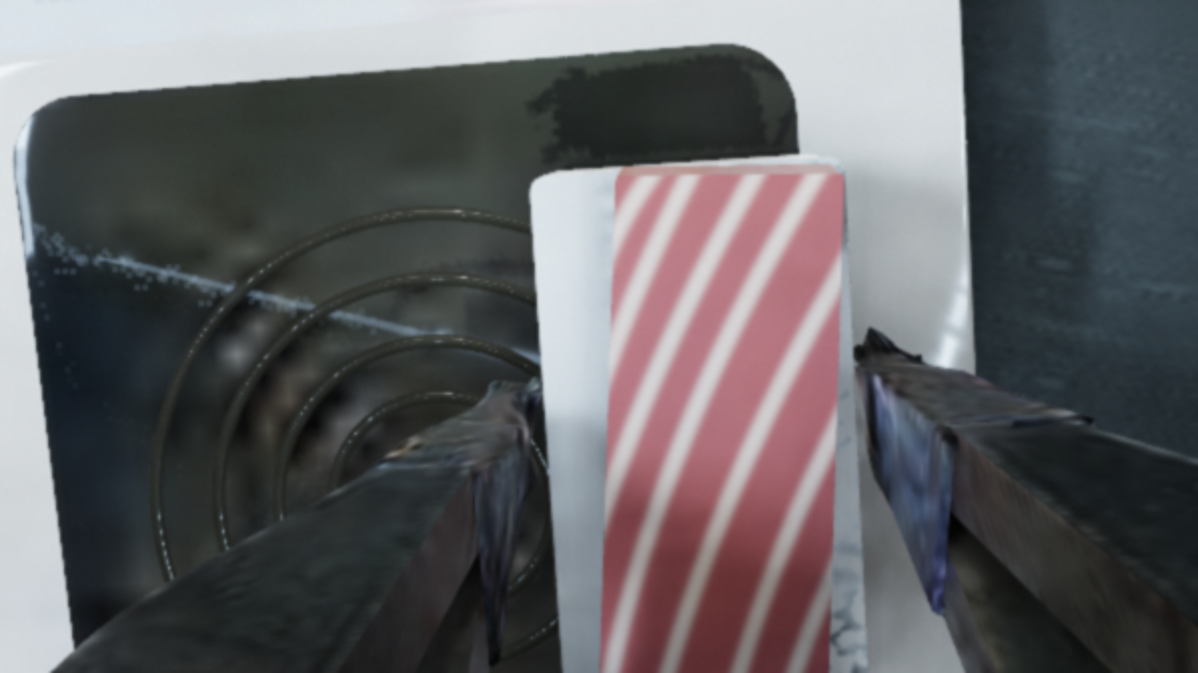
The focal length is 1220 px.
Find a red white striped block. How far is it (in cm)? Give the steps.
Pixel: (744, 547)
Endpoints: (605, 502), (833, 509)
Apparent size = √((833 − 605)² + (509 − 502)²) = 228 px
Physical size ≈ 2.4 cm
Depth = focal length × physical size ÷ apparent size = 1220 × 2.4 ÷ 228 = 12.8 cm
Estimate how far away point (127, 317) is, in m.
0.18
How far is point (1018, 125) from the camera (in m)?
0.20
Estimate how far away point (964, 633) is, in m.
0.12
